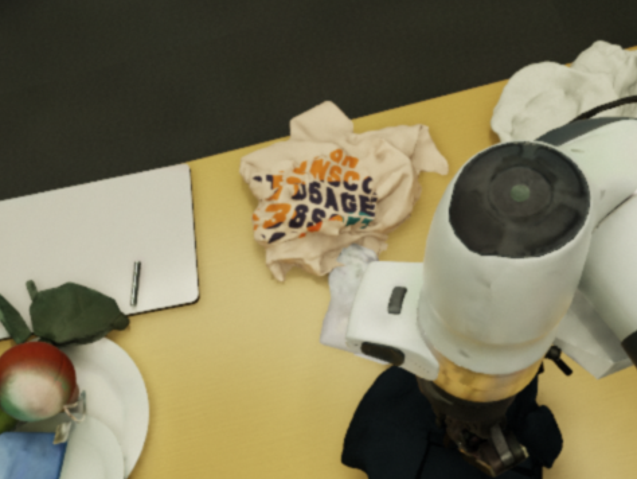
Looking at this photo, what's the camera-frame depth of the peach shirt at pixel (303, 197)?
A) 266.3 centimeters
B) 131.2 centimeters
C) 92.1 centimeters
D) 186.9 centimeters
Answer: C
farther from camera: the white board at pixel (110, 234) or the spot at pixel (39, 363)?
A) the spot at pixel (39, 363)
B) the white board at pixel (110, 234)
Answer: B
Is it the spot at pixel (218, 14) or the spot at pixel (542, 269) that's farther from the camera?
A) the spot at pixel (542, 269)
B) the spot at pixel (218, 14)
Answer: B
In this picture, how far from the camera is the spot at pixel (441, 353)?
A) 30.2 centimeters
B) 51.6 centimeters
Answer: B
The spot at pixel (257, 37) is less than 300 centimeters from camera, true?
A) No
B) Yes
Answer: B
